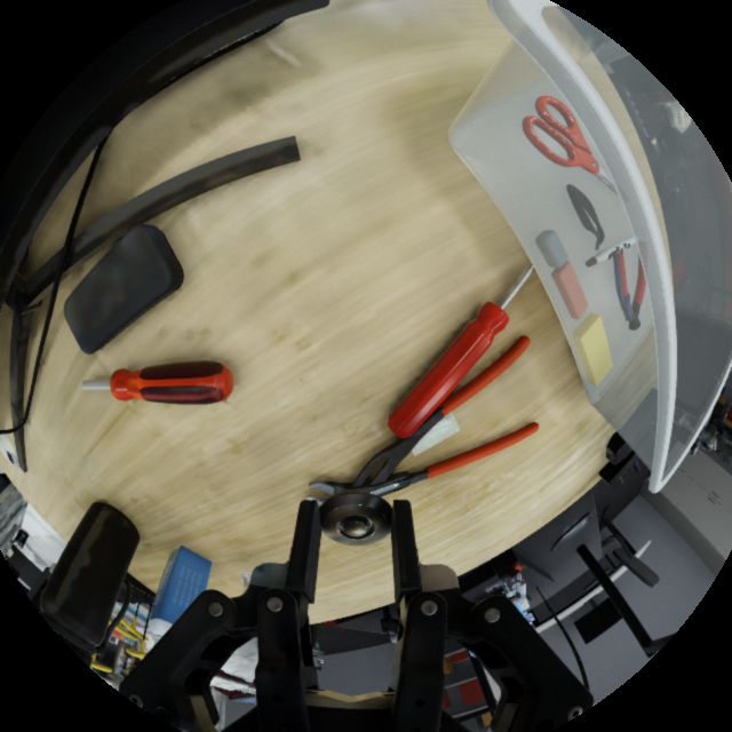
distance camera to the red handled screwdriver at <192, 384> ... 6 inches
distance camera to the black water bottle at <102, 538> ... 7 inches
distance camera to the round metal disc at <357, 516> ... 4 inches
